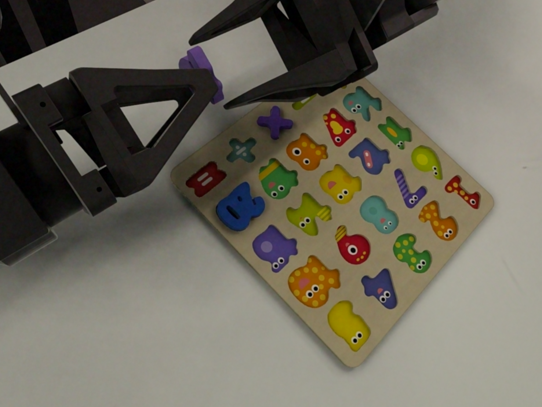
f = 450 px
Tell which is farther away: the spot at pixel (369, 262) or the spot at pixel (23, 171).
the spot at pixel (369, 262)
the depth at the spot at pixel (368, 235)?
approx. 407 mm
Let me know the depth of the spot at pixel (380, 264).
approx. 399 mm
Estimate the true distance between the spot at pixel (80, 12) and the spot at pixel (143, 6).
approx. 779 mm
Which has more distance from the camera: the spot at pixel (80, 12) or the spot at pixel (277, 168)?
the spot at pixel (80, 12)
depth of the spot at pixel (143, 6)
approx. 459 mm
